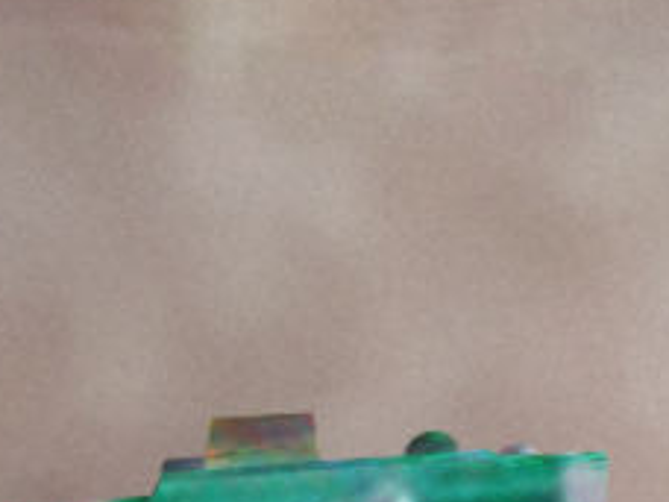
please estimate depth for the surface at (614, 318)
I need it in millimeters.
That's 142 millimeters.
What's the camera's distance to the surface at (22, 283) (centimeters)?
The camera is 14.1 centimeters from the surface at (22, 283).
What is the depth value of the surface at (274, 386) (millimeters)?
Maybe 147 millimeters.
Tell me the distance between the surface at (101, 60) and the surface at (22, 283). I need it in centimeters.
About 2.9 centimeters, straight-line.
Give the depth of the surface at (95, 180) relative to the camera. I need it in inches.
Estimated at 5.3 inches.
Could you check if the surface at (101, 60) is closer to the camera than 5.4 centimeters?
No
